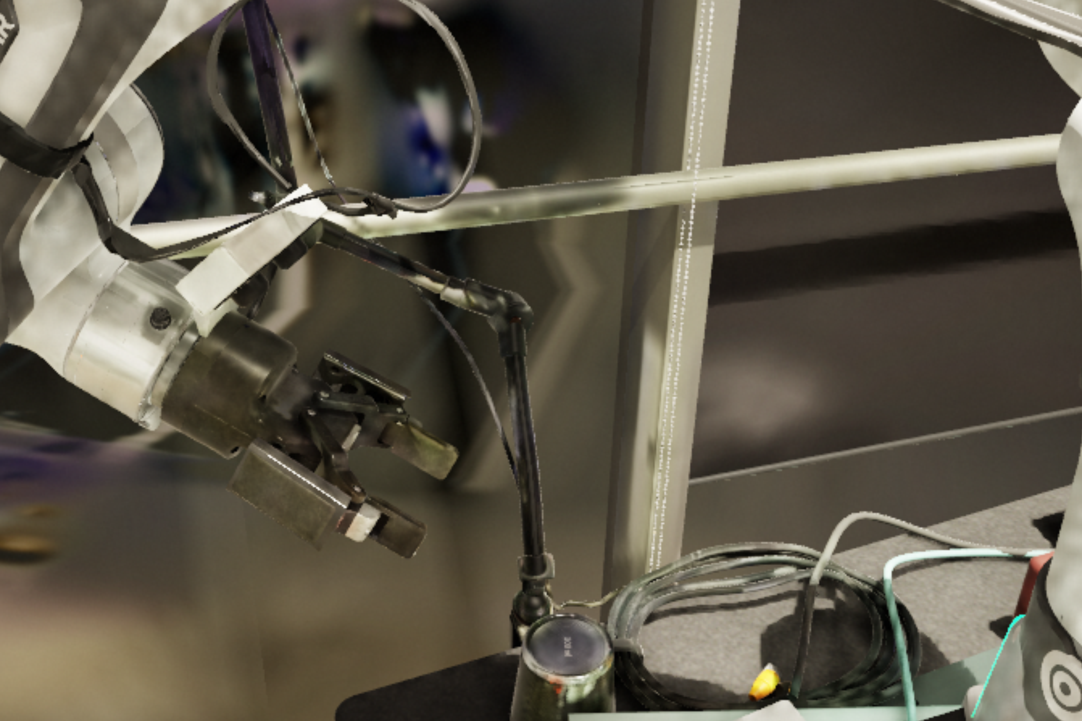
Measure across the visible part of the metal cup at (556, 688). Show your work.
True size ≈ 6.2 cm
Edge pixels: (516, 681), (614, 700)
Apparent size = √((614 − 516)² + (700 − 681)²) = 100 px
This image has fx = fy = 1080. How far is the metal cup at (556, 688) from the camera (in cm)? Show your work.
Depth = focal length × true size / apparent size = 1080 × 6.2 / 100 = 67.0 cm
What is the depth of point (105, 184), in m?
0.53
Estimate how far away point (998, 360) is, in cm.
161.6
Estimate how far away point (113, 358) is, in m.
0.58
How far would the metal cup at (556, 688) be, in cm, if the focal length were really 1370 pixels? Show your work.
Depth = focal length × true size / apparent size = 1370 × 6.2 / 100 = 84.9 cm
